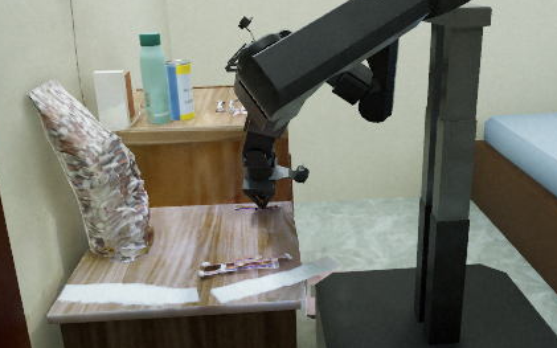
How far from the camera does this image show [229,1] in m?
2.468

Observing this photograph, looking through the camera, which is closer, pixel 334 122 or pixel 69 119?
pixel 69 119

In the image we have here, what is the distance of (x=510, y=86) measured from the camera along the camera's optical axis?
8.725 feet

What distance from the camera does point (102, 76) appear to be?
1210 mm

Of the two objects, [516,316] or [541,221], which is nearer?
[516,316]

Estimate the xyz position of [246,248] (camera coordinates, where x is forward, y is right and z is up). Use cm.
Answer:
(110.6, -6.4, -14.8)

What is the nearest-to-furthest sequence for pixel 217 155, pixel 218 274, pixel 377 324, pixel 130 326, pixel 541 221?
pixel 130 326, pixel 218 274, pixel 217 155, pixel 377 324, pixel 541 221

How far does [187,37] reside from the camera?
2.520m

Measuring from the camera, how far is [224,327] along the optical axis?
0.960 m

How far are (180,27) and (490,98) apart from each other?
1550 mm

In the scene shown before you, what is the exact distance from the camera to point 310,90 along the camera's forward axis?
83.3cm

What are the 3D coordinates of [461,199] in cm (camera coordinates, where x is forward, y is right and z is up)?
(125.9, 42.6, -5.8)

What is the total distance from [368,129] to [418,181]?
0.406 m

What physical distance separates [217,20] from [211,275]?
1.738m

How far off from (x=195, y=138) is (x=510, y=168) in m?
1.634

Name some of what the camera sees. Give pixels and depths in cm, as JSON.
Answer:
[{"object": "white box", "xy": [111, 105], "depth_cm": 123.4}, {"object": "teal bottle", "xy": [158, 94], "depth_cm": 124.7}]

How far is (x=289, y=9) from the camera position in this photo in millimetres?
2490

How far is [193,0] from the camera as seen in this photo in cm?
246.1
